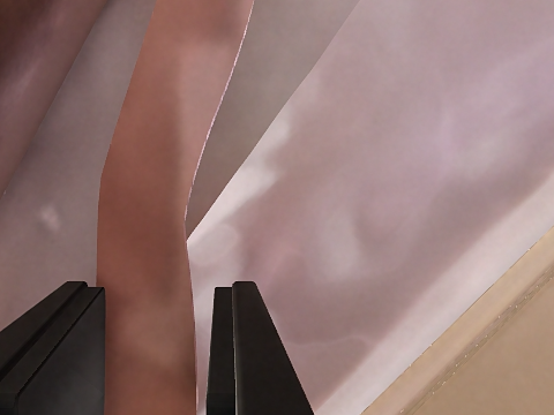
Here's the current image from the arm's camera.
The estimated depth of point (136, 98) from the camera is 9cm.
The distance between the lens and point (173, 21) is 9cm.
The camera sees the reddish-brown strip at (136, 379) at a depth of 9cm.
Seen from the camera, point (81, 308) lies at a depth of 8cm.
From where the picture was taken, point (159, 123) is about 9cm away.
